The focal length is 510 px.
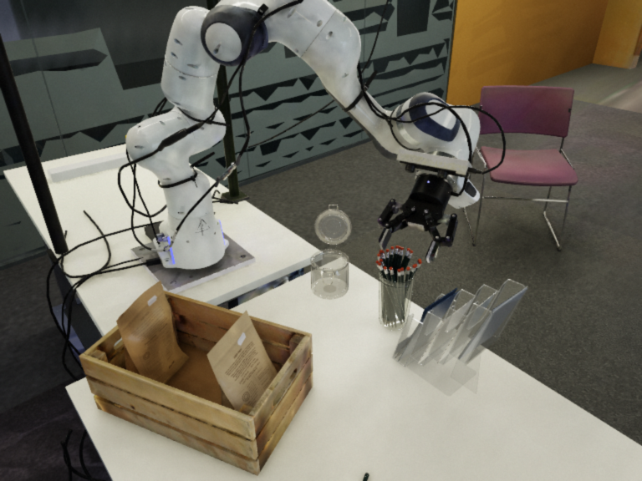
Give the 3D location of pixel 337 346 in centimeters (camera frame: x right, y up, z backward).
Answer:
(3.6, -23.3, -112.1)

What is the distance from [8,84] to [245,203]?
0.734 metres

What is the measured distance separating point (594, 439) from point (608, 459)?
0.134 ft

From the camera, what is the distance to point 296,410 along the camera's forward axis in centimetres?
96.1

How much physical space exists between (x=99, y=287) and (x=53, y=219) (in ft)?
0.822

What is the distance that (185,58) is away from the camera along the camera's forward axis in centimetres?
99.5

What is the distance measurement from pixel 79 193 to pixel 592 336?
2141 mm

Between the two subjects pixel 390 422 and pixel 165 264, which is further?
pixel 165 264

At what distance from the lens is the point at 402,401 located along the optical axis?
3.239 ft

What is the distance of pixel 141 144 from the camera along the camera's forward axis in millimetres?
1081

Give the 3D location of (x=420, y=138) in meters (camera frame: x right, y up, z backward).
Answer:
(0.195, 0.200, -0.991)

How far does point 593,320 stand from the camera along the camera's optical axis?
2.299 m

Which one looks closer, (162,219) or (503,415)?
(503,415)

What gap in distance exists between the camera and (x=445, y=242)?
93.4cm

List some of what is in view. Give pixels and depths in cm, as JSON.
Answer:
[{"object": "clear glass jar", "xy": [328, 278], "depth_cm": 122.7}, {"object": "clear cup", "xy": [394, 314], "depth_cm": 112.8}, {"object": "mauve chair", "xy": [525, 169], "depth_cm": 262.4}, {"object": "clear leaflet holder", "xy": [475, 333], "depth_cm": 87.1}, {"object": "brown paper bag", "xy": [145, 332], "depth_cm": 95.1}]

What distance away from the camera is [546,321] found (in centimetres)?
229.3

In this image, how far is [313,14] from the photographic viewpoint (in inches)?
35.30

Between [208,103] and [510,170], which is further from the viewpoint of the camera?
[510,170]
